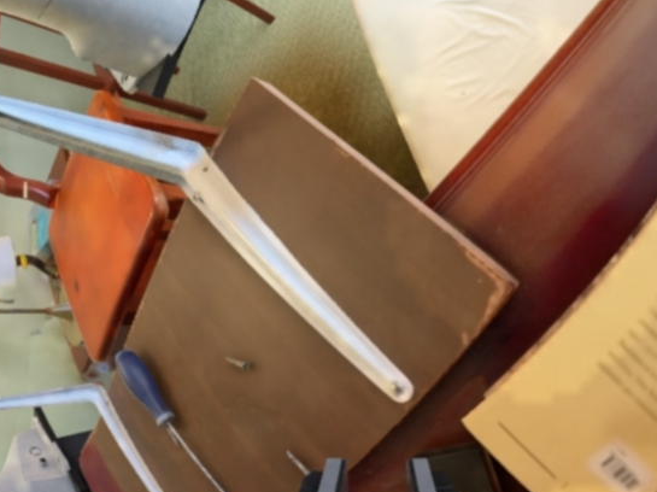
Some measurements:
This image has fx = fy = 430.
Seen from the wrist camera, the blue handled screwdriver near <133, 375> is offset from the fingertips by 0.217 m left.
The off-center distance of the brown wooden board near <324, 367> from the gripper centerline is 0.033 m left.
Getting the TCP in line with the point at <193, 276> takes 0.146 m left and 0.052 m up.
